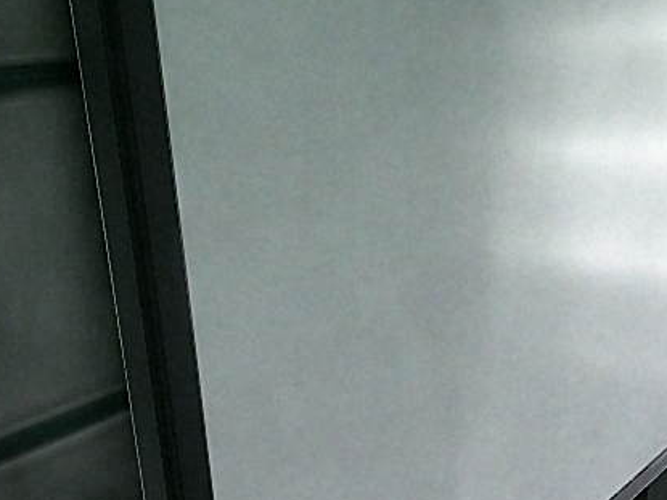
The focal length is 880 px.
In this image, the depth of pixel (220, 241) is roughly 8.7 cm.
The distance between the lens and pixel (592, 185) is 13.7 cm.
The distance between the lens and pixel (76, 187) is 9.3 cm.
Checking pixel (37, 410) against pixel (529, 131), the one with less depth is pixel (37, 410).
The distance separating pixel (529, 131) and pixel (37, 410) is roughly 7.3 cm.
